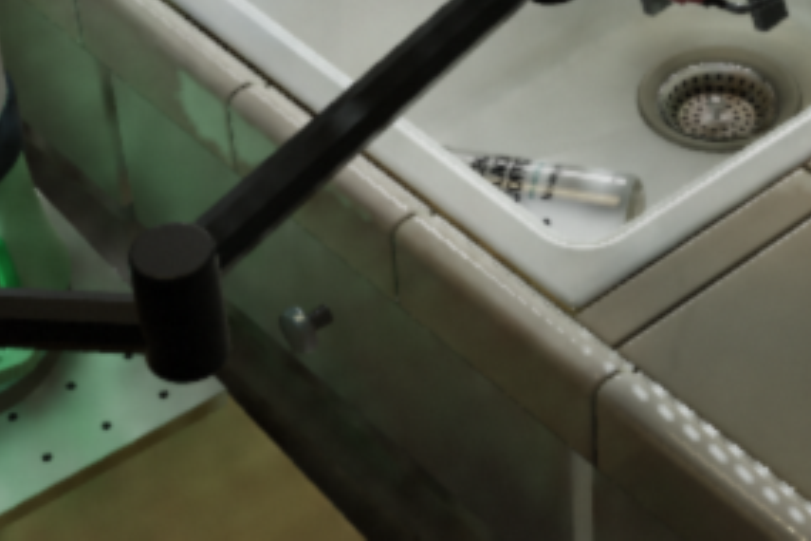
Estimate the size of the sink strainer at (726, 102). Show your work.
Real span ≈ 8.1 cm
Endpoints: (657, 102), (776, 102)
Apparent span = 776 - 657 = 119 px
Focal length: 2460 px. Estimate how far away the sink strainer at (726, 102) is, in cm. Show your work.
Distance from the camera = focal length × real span / apparent span = 2460 × 8.1 / 119 = 167.4 cm
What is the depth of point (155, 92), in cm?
142.6
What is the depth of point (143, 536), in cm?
136.3
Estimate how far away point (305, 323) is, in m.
1.393
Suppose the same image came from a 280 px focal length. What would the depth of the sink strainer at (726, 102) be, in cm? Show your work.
Distance from the camera = focal length × real span / apparent span = 280 × 8.1 / 119 = 19.1 cm
